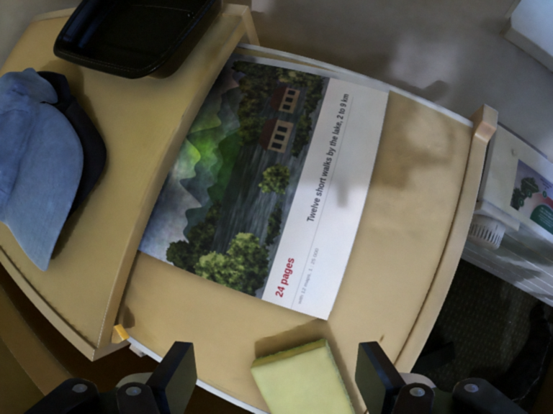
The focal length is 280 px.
What is the Euclidean distance from the gripper fingertips to the yellow sponge at (304, 374) (cm)? A rough figure will do. Answer: About 10 cm.
Is the spot at pixel (145, 26) left or right of the robot hand? Answer: Left.
Along the gripper's axis, how far is the spot at pixel (145, 26) ahead of the jaws (cm)? A rough figure will do. Answer: About 13 cm.
the 3d offset from hand to the spot at pixel (291, 261) in hand frame
In cm, please. A rough figure will do. Answer: Right: 1 cm, up: 2 cm and forward: 11 cm.
To get my fingers lined up with the spot at pixel (79, 269), which way and how far do I move sideways (cm)? A rough figure will do. Answer: Left: 19 cm.
